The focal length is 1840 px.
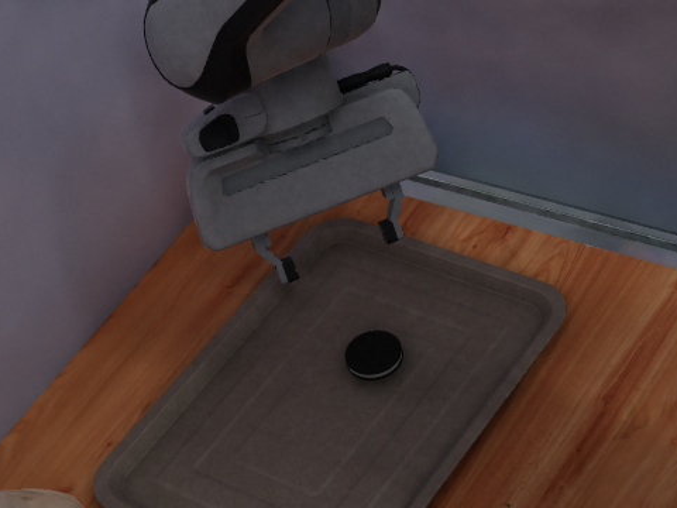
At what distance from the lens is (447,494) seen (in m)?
1.390

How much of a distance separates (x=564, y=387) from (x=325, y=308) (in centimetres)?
22.8

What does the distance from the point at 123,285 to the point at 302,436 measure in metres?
0.251

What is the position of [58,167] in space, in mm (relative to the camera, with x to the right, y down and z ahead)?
(-228, -71, 1498)

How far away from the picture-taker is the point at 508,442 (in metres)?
1.414

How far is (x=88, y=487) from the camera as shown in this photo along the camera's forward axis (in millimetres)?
1468

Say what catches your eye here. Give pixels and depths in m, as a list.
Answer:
- black round toy sweet (377, 359): 1.486 m

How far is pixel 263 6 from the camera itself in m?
1.217

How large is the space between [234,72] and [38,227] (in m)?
0.295

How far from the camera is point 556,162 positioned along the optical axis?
1.641 m

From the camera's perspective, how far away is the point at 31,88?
4.748ft

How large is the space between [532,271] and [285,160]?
24.2cm

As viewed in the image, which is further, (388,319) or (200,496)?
(388,319)

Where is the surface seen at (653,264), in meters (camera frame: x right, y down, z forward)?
(0.261, 0.009, 1.518)

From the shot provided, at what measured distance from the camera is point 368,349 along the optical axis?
1.495m

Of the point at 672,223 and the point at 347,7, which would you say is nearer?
the point at 347,7

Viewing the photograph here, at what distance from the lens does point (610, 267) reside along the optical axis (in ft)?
5.004

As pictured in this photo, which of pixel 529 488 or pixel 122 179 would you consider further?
pixel 122 179
